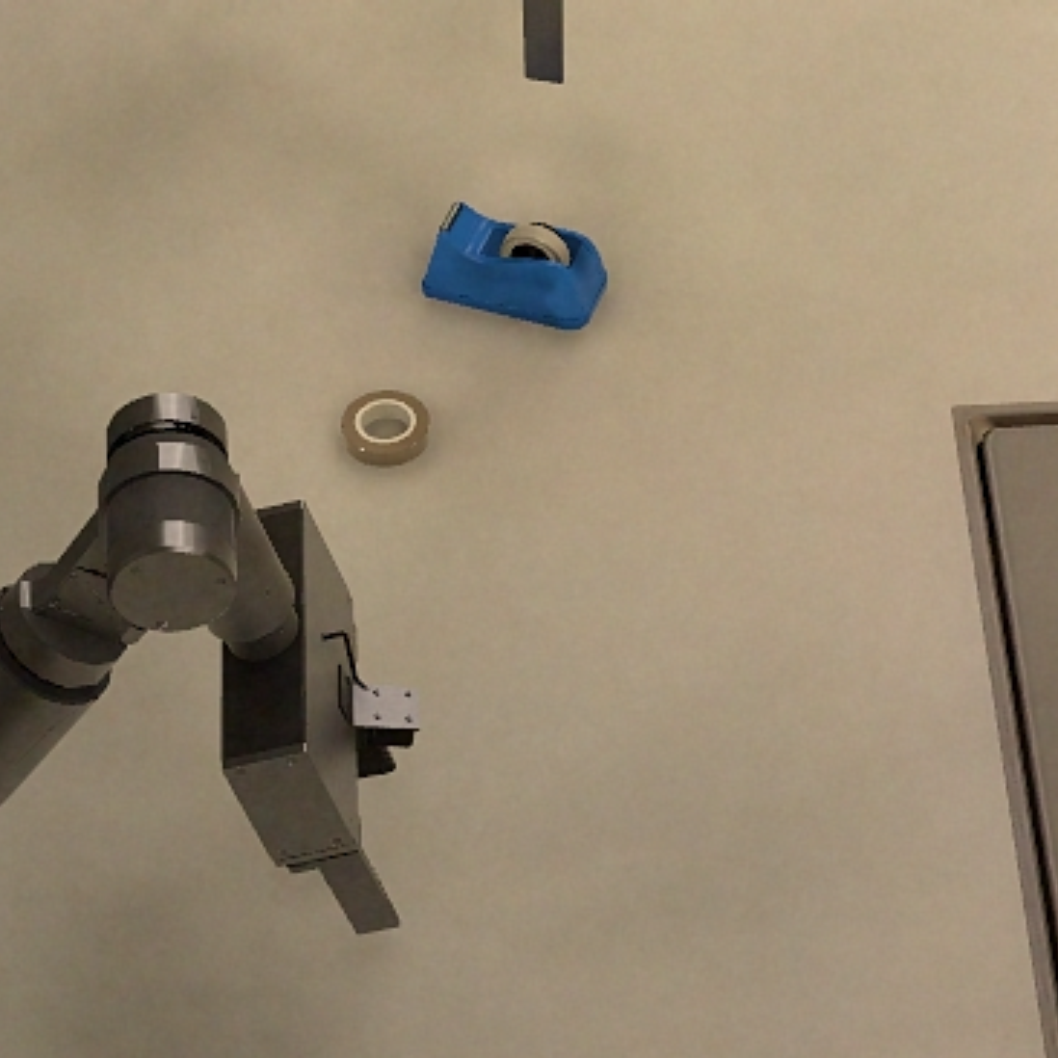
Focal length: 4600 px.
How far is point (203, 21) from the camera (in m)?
2.970
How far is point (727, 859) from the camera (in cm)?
249.7
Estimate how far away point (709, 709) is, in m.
2.570
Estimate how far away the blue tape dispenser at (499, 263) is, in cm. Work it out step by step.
Real size ≈ 10.8 cm
Edge pixels: (433, 247), (606, 291)
Apparent size = √((606 − 433)² + (291 − 247)²) = 179 px
Distance = focal length × real size ÷ apparent size = 4600 × 10.8 ÷ 179 = 277.5 cm
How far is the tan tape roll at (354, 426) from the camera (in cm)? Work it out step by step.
Real size ≈ 5.2 cm
Edge pixels: (341, 429), (429, 429)
Apparent size = 429 − 341 = 88 px
Distance = focal length × real size ÷ apparent size = 4600 × 5.2 ÷ 88 = 271.8 cm
